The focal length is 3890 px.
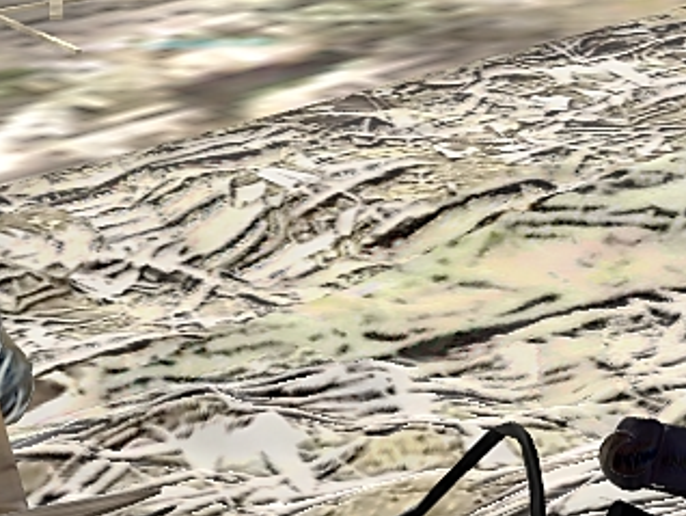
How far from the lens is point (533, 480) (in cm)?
143.5

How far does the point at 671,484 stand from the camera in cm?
208.8

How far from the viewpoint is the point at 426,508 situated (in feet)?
5.040

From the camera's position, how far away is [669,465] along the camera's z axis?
6.816 feet
